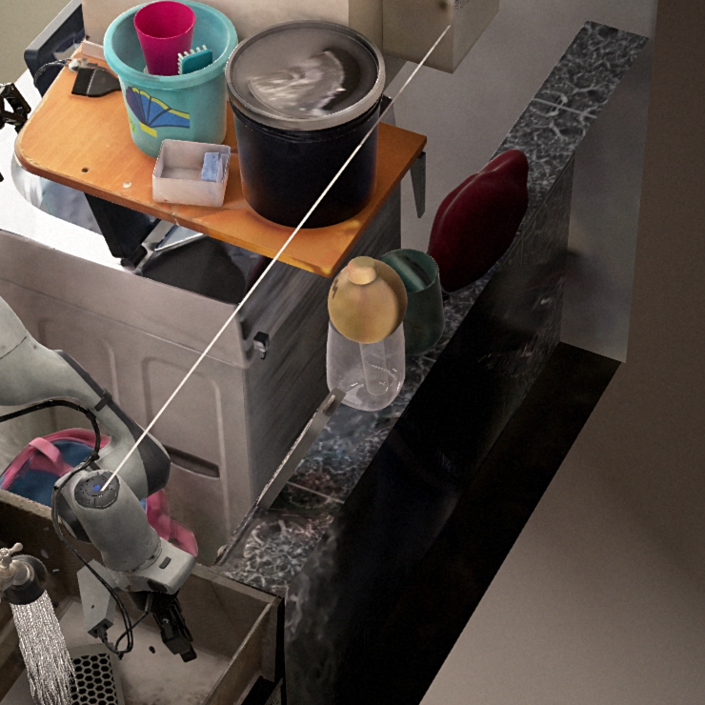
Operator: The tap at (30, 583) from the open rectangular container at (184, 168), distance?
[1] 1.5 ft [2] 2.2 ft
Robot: 2
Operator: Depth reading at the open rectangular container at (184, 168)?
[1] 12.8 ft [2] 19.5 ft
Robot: 1
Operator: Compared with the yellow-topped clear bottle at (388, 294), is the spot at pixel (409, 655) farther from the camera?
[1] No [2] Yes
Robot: 2
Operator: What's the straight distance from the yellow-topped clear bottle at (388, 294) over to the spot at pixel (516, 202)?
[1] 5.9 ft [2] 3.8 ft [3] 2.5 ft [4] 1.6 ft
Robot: 4
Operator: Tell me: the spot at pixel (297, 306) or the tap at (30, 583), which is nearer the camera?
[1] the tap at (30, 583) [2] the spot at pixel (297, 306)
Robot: 1
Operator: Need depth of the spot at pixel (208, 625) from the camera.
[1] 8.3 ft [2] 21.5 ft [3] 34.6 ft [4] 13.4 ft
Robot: 4
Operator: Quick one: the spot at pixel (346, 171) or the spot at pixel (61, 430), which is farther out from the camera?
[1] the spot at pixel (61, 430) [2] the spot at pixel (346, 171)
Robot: 1
